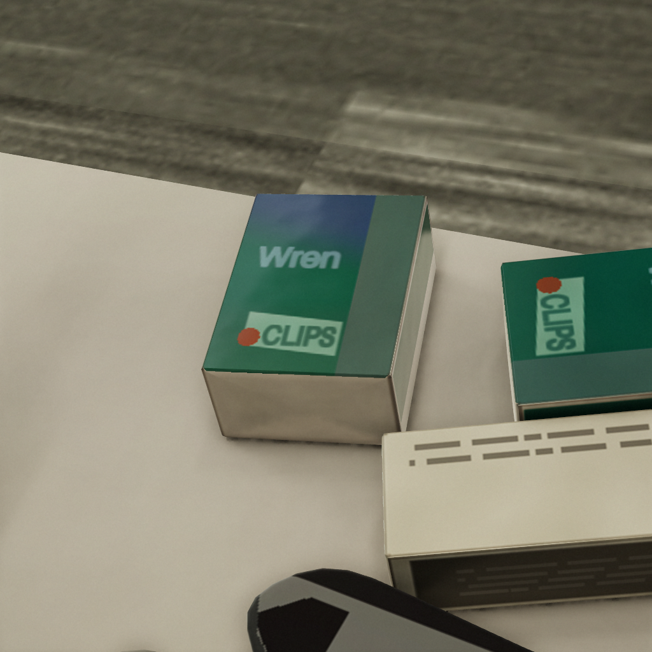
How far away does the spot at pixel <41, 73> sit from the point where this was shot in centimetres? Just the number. 186
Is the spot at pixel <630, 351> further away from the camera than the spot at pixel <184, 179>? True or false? false
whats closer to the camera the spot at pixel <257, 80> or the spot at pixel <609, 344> spot at pixel <609, 344>
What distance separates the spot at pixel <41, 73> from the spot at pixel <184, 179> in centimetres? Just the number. 31
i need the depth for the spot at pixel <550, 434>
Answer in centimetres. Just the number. 38
